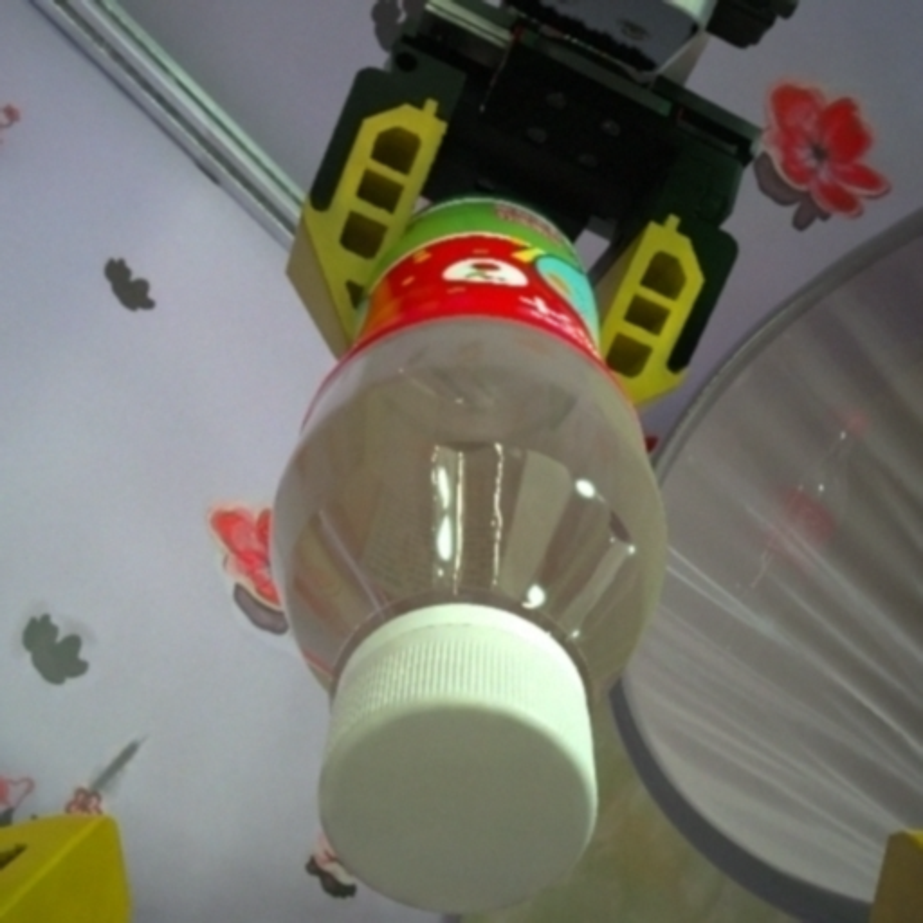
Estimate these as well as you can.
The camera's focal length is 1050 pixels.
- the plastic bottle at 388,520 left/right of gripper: left
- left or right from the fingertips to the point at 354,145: left
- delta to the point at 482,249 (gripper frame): 0.005 m left; 0.019 m up; 0.156 m forward
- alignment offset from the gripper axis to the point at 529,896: 0.003 m right; 0.017 m down
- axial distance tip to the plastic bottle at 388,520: 0.047 m
